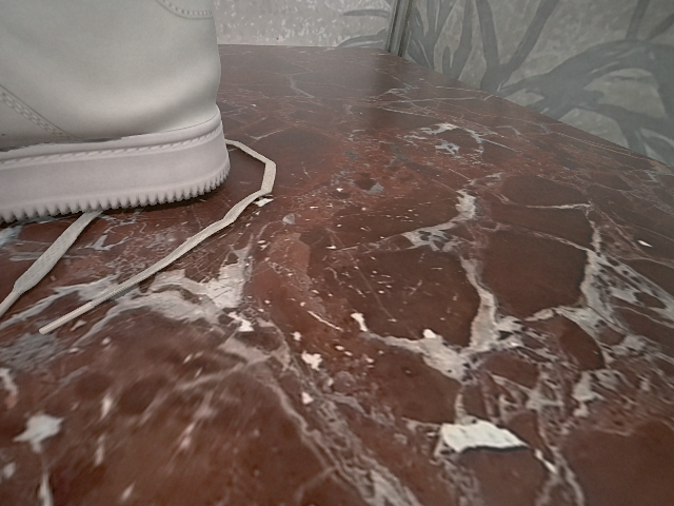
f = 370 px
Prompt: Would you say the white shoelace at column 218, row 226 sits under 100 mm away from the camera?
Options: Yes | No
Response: No

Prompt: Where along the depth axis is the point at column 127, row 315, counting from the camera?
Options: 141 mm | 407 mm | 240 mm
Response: 141 mm

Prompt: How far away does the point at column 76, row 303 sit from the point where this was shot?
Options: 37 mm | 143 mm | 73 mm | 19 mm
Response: 143 mm

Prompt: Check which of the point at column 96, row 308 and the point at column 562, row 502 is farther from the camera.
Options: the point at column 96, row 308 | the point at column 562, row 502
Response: the point at column 96, row 308

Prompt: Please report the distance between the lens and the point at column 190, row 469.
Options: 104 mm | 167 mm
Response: 104 mm

